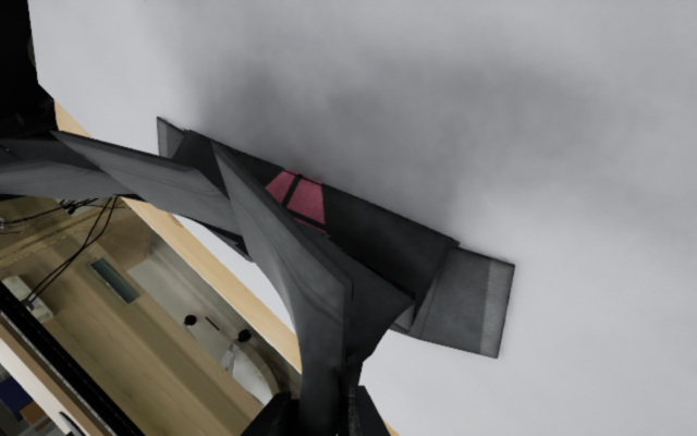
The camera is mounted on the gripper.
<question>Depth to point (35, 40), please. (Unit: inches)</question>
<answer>It's 19.2 inches away.</answer>
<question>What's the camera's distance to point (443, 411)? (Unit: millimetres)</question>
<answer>About 405 millimetres.</answer>
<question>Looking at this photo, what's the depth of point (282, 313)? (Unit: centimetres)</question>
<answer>The camera is 48.2 centimetres from point (282, 313).</answer>
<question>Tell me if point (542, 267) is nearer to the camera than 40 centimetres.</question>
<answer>Yes</answer>
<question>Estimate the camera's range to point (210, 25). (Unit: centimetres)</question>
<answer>Depth: 32.7 centimetres.</answer>
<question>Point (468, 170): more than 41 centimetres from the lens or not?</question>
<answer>No</answer>
